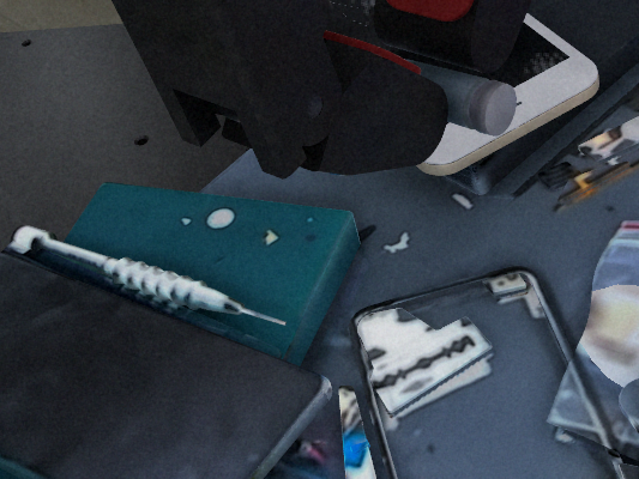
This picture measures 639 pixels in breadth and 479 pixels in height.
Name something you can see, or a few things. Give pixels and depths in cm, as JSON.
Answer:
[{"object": "narrow tapered strip", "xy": [349, 418], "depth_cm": 43.1}, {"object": "razor blades", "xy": [404, 358], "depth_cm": 44.6}, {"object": "silver screwdriver", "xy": [181, 286], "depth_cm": 45.7}]

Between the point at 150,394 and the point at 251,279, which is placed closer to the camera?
the point at 150,394

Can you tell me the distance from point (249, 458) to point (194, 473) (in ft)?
0.057

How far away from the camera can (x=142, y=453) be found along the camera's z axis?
1.343 feet

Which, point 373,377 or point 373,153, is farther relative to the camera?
point 373,377

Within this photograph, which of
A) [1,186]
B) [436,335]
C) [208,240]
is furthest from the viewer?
[1,186]

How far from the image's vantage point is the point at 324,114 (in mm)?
352

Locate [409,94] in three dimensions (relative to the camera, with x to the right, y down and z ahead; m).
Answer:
(0.026, -0.042, 0.380)

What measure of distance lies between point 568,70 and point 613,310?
10.7 cm

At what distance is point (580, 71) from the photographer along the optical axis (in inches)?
19.55

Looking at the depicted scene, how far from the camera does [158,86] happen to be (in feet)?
1.170

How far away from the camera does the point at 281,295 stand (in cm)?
45.8

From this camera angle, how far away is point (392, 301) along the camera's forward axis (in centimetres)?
46.4

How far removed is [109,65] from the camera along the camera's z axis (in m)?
1.183

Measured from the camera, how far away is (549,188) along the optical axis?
488mm

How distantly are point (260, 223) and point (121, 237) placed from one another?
0.054m

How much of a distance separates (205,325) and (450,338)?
0.083 metres

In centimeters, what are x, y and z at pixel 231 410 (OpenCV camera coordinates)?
(-2.7, 5.3, 41.4)
